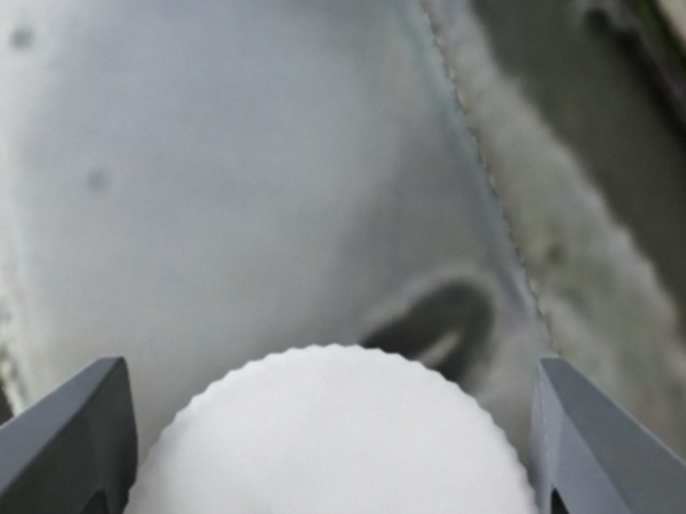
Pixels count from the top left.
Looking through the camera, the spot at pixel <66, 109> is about 6.7 inches away.
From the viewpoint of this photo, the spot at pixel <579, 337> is 6.4 inches away.
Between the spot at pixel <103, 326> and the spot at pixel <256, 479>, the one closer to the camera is the spot at pixel <256, 479>.
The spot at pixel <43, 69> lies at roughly 6.8 inches from the camera.
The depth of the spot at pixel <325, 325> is 6.4 inches.
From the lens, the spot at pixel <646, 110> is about 6.7 inches away.
